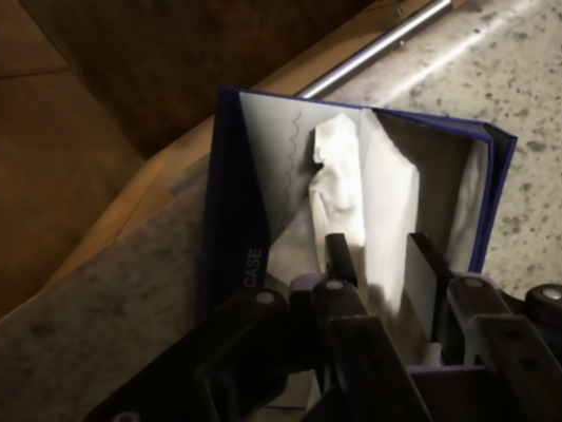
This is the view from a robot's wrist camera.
<question>For the surface at [167, 69] and the surface at [0, 272], which is farther from the camera?
[A] the surface at [167, 69]
[B] the surface at [0, 272]</question>
<answer>A</answer>
<question>For the surface at [536, 166] and the surface at [294, 331], which is farther from the camera?
[A] the surface at [294, 331]
[B] the surface at [536, 166]</question>
<answer>B</answer>
<question>For the surface at [383, 350] and the surface at [449, 318], which is farther from the camera?
[A] the surface at [383, 350]
[B] the surface at [449, 318]</question>
<answer>B</answer>
<question>What's the camera's distance to the surface at [188, 360]?
[A] 14 centimetres
[B] 10 centimetres</question>
<answer>B</answer>
<question>How much distance lies between the surface at [167, 69] and the surface at [383, 350], point to point?
[A] 103 centimetres
[B] 167 centimetres</question>
<answer>A</answer>
<question>What's the spatial distance between the surface at [449, 318] and the surface at [0, 272]?
[A] 41 centimetres
[B] 25 centimetres</question>
<answer>A</answer>
